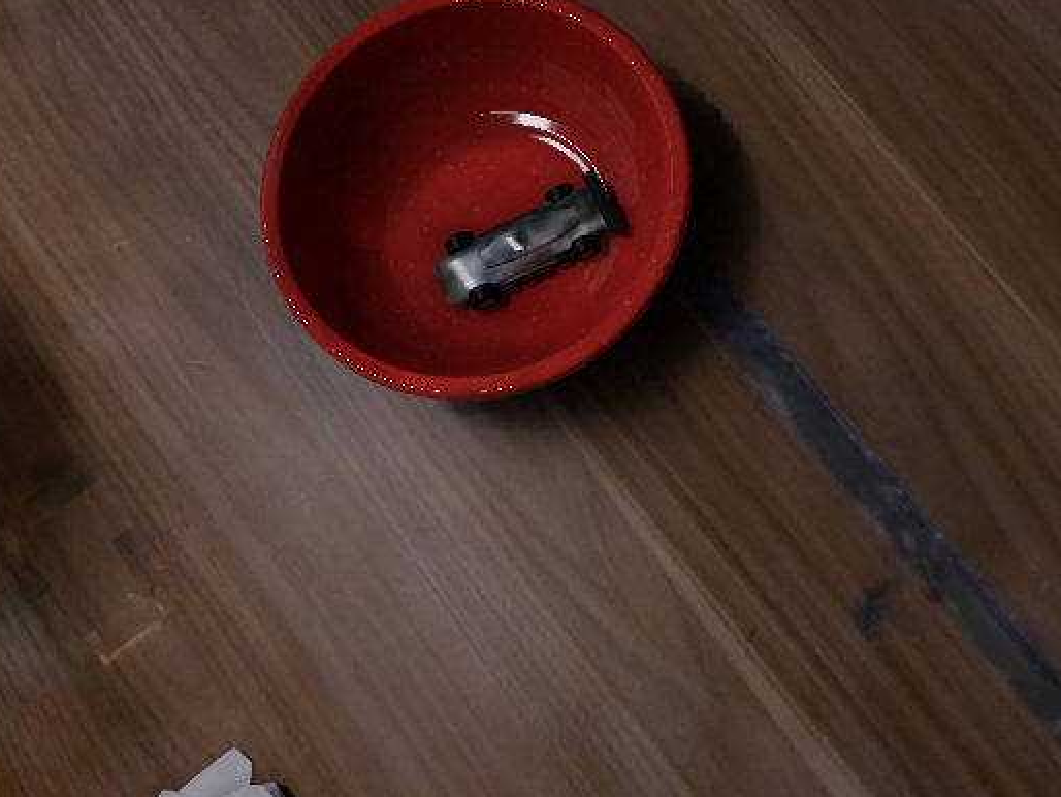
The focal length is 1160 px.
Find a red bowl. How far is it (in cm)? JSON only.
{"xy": [397, 143], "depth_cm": 48.6}
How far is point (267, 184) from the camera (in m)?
0.441
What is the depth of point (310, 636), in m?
0.459
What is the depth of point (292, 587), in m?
0.464
